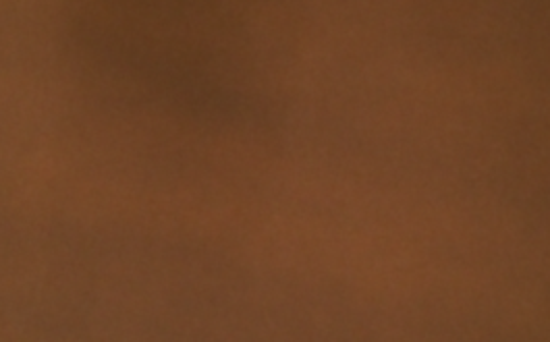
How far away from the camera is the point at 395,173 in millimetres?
455

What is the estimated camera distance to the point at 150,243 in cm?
47.9

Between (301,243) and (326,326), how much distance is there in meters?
0.01

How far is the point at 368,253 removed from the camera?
464 millimetres

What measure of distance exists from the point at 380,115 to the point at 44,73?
4.2 cm

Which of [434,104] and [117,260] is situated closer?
[434,104]

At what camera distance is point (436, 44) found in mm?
443

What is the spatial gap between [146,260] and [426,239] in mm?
38

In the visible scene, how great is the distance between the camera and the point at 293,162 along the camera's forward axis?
462mm

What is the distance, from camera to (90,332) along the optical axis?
49.1 cm

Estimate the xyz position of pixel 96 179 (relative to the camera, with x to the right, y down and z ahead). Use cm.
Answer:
(-2.0, 0.1, 47.7)

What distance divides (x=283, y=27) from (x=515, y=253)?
3.5 centimetres

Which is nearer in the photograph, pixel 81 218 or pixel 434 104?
pixel 434 104

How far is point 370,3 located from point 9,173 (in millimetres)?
59

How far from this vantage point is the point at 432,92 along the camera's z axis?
44.7cm

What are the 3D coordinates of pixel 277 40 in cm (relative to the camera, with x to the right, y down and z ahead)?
(0.0, -1.4, 45.3)

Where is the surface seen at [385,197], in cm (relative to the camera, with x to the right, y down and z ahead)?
(1.2, 0.3, 45.8)

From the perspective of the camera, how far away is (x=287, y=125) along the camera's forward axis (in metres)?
0.46

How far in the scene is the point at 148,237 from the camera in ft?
1.57
